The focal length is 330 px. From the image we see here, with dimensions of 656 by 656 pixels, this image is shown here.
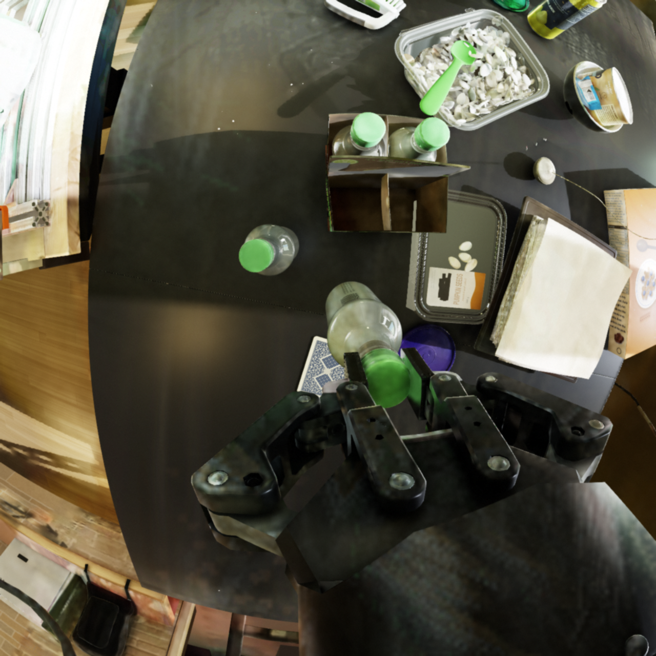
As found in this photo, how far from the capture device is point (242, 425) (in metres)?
0.474

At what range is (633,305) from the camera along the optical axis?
1.247ft

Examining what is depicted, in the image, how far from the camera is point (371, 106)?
348 mm

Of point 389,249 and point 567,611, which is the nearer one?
point 567,611

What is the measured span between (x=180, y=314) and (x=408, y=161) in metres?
0.348

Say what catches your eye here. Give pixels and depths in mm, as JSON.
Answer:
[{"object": "small rounded disc", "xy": [540, 173], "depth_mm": 349}, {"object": "clear food container", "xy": [484, 18], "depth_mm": 254}]

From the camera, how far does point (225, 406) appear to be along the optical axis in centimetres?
46.4

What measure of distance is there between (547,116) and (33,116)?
2.394 ft

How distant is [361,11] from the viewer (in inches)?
11.81

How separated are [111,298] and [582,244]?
64.8 cm

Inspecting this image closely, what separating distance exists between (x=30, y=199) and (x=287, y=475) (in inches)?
18.60

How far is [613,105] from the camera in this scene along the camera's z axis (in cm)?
24.6

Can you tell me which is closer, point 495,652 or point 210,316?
point 495,652

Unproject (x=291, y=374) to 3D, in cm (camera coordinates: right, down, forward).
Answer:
(-5.1, 6.4, 45.0)

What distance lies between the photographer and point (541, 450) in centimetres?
10.1

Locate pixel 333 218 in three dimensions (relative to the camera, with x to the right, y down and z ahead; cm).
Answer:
(0.7, -13.4, 38.8)

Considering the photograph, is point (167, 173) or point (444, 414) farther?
point (167, 173)

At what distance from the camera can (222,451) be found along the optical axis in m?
0.088
